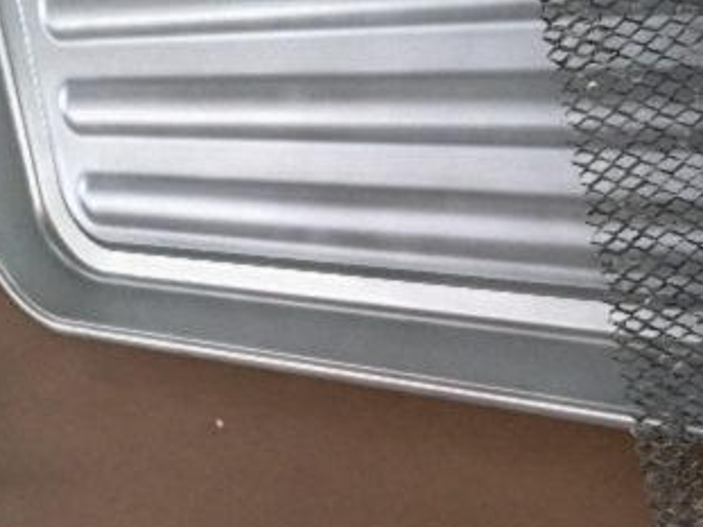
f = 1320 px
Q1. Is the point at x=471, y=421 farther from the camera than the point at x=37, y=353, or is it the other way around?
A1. The point at x=37, y=353

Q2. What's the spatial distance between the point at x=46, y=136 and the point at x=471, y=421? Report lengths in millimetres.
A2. 121 millimetres

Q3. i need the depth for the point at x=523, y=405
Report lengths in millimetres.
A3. 219 millimetres

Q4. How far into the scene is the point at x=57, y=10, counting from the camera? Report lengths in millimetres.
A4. 284 millimetres

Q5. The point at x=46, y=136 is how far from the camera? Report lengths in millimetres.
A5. 304 millimetres

